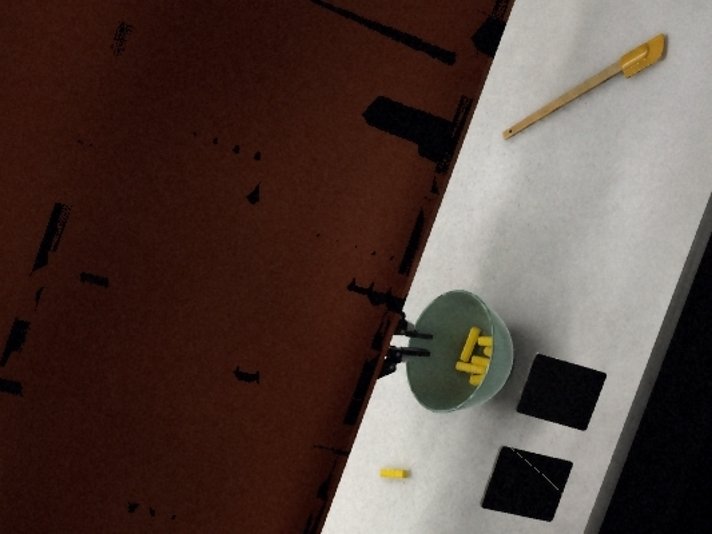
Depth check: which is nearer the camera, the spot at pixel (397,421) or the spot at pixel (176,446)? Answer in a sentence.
The nearer one is the spot at pixel (176,446).
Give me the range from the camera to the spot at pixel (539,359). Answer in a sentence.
The camera is 1.77m from the spot at pixel (539,359).
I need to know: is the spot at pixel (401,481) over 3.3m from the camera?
no
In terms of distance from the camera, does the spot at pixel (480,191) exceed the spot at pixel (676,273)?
yes
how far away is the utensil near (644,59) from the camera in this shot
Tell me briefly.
Close to 2.14m.
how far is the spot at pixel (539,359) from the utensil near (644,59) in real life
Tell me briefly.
approx 0.56m
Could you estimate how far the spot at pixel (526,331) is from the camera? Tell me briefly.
Approximately 2.20m.
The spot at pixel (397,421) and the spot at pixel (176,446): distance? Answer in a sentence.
It comes to 0.85m.
